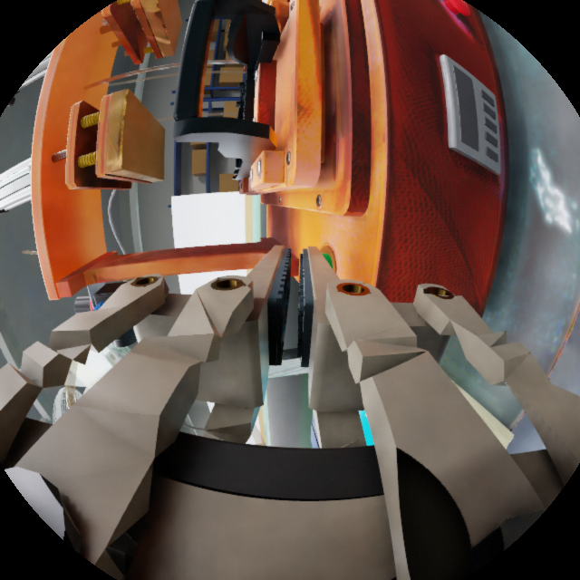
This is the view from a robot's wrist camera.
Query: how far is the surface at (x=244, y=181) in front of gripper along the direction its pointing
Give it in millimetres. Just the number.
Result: 135
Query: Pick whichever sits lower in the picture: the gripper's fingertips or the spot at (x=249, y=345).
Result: the spot at (x=249, y=345)
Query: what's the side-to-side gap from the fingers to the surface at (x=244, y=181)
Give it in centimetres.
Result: left by 5.3
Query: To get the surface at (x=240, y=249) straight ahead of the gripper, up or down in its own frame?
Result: down
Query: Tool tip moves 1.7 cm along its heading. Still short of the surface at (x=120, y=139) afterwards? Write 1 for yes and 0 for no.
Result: 1
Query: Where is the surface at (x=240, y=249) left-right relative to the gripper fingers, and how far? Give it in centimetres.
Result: left by 5.5
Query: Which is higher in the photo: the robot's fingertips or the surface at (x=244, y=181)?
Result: the surface at (x=244, y=181)
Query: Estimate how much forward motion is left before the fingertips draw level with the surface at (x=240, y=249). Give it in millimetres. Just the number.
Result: 117
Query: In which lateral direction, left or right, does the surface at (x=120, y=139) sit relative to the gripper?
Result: left
